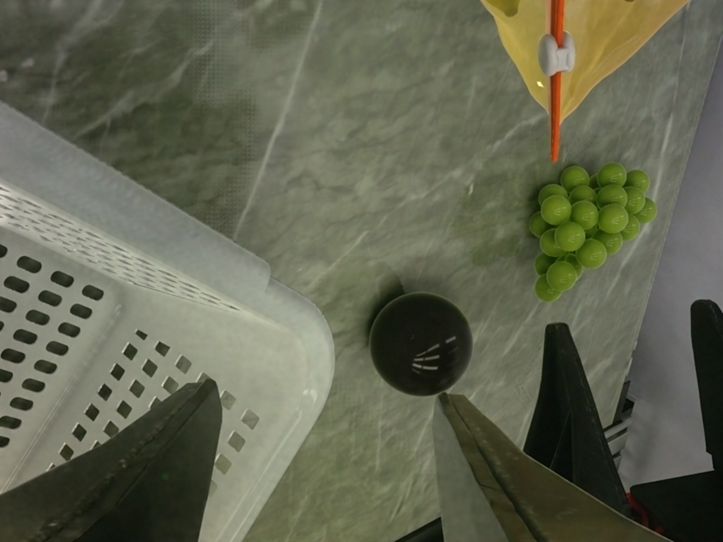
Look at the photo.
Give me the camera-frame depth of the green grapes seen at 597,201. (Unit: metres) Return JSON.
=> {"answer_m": 0.514}
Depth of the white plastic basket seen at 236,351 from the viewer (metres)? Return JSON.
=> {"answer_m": 0.314}
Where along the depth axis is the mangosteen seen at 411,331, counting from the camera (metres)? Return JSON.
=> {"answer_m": 0.437}
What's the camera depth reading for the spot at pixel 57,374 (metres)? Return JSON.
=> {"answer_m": 0.341}
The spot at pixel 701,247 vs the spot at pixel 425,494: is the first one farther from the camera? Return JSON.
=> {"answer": true}
